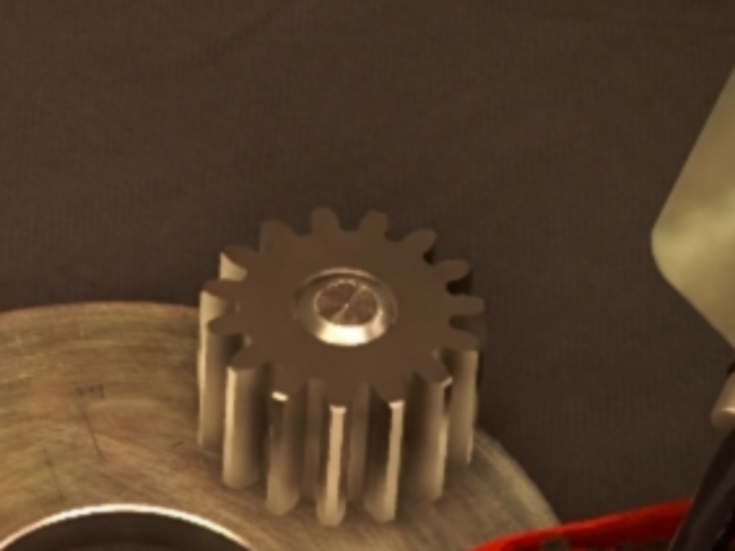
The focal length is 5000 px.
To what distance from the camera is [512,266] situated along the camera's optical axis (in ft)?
2.60

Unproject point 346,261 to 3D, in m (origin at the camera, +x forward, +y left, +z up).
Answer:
(0.743, 0.003, 0.002)

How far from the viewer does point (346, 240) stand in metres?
0.75

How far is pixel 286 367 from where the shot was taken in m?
0.73

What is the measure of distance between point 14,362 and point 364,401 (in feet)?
0.20

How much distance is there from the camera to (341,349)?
0.73m

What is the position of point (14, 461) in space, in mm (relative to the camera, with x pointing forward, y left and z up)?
(746, 53, -28)

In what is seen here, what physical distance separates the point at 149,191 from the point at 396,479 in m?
0.09

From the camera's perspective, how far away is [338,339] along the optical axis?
733mm

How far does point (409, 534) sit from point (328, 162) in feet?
0.29

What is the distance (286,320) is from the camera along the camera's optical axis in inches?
28.89

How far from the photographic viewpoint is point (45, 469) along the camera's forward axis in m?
0.74

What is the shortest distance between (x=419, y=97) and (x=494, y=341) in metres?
0.06

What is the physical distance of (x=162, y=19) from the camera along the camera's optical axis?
0.83 metres

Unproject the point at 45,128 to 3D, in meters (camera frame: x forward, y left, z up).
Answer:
(0.809, 0.052, 0.024)

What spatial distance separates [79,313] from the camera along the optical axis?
768 mm
